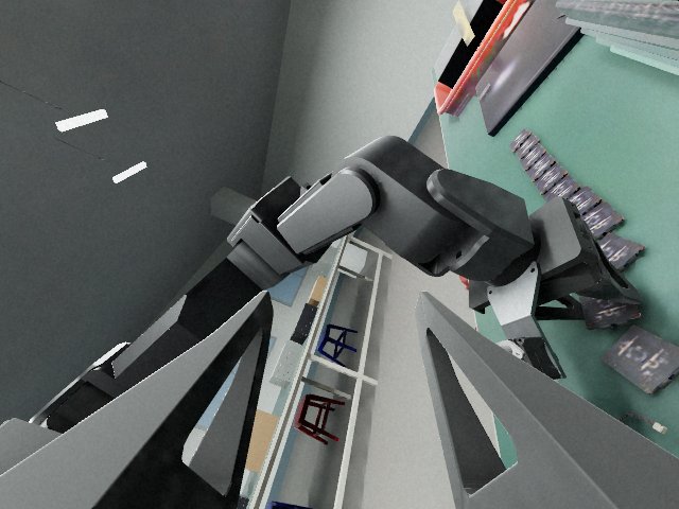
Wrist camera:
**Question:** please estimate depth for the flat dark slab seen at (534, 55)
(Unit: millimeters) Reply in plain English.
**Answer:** From where the picture was taken, the flat dark slab seen at (534, 55) is about 514 mm away.

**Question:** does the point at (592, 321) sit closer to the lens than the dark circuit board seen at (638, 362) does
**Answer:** No.

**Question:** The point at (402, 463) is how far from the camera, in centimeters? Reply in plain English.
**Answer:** Along the camera's viewing axis, the point at (402, 463) is 151.1 cm out.

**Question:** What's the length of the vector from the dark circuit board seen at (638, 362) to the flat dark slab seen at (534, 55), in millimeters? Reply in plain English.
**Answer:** From the dark circuit board seen at (638, 362) to the flat dark slab seen at (534, 55) it is 619 mm.

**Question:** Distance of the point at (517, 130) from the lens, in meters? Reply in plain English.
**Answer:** The point at (517, 130) has a depth from the camera of 0.486 m.

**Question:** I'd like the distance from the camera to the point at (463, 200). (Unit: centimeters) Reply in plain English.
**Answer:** The camera is separated from the point at (463, 200) by 17.2 cm.

